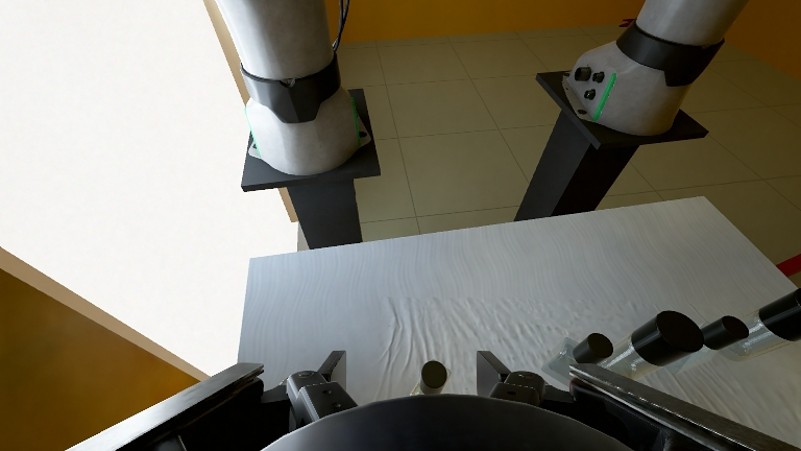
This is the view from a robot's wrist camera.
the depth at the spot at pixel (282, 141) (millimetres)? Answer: 436 mm
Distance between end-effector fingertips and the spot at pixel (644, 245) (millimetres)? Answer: 390 mm
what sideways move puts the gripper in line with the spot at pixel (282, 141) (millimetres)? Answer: left 162 mm
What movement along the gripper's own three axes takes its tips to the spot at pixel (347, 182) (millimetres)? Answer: left 95 mm; up 190 mm; forward 381 mm
